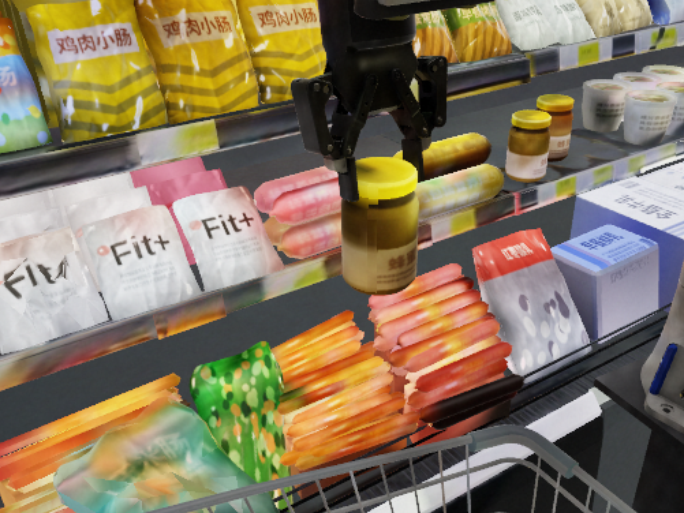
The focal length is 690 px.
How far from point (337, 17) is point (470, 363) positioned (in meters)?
0.67

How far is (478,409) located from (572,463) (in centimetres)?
38.6

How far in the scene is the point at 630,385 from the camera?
83.2 centimetres

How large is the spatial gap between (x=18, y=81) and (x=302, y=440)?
56.4 centimetres

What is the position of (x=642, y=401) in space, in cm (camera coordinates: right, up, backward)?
(35.1, -17.0, -80.6)

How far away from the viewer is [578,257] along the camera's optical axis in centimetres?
127.1

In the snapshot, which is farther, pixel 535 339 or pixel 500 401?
pixel 535 339

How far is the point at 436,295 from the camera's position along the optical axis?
1147mm

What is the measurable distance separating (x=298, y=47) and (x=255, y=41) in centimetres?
5.2

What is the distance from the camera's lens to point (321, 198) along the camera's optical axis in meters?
0.96

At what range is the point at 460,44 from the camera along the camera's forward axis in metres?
1.00

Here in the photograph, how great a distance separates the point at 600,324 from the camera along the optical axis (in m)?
1.26

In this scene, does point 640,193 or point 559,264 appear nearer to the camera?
point 559,264

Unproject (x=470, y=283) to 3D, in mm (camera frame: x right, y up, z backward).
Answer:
(219, -46, -1181)

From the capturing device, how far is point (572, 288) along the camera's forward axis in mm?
1281

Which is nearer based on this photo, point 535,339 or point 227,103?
point 227,103

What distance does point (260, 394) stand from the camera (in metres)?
0.96
